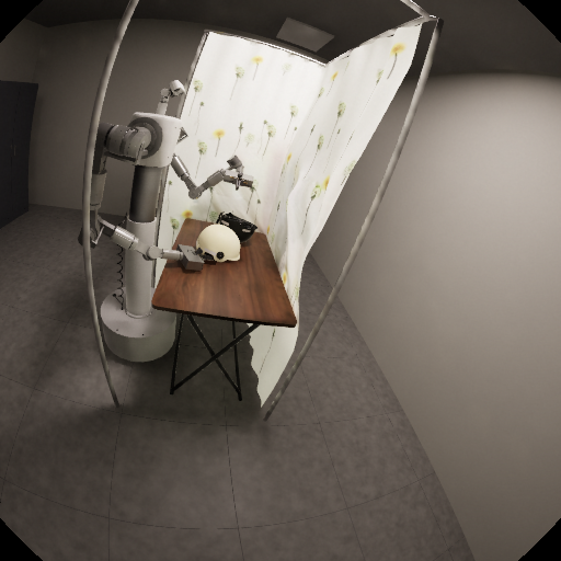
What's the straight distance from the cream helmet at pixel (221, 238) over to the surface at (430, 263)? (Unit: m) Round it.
1.6 metres
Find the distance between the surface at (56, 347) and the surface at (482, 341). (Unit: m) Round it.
2.8 metres
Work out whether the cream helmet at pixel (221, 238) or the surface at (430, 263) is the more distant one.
the surface at (430, 263)
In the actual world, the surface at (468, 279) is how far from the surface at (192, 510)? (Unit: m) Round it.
2.1 metres
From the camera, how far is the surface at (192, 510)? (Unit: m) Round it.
0.8 metres
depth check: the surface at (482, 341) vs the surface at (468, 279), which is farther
the surface at (468, 279)
